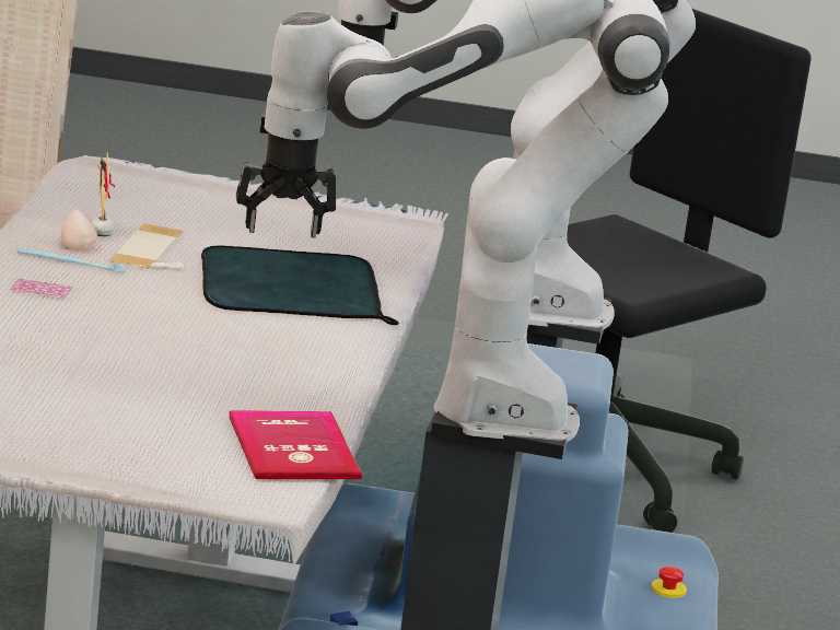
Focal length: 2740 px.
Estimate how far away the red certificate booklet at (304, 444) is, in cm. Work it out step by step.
Physical size ≈ 16.1 cm
Edge pixels: (240, 444), (347, 444)
Apparent size = 347 − 240 = 107 px
Depth = focal length × physical size ÷ apparent size = 2740 × 16.1 ÷ 107 = 412.3 cm
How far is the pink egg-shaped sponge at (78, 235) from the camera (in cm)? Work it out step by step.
Physical size ≈ 6.6 cm
Edge pixels: (64, 221), (91, 248)
Apparent size = √((91 − 64)² + (248 − 221)²) = 38 px
Depth = focal length × physical size ÷ apparent size = 2740 × 6.6 ÷ 38 = 475.9 cm
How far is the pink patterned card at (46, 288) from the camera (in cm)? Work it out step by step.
Physical size ≈ 9.3 cm
Edge pixels: (14, 284), (69, 292)
Apparent size = √((69 − 14)² + (292 − 284)²) = 56 px
Depth = focal length × physical size ÷ apparent size = 2740 × 9.3 ÷ 56 = 455.0 cm
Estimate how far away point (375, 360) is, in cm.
441.8
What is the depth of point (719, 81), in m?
5.810
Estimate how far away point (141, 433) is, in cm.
404.6
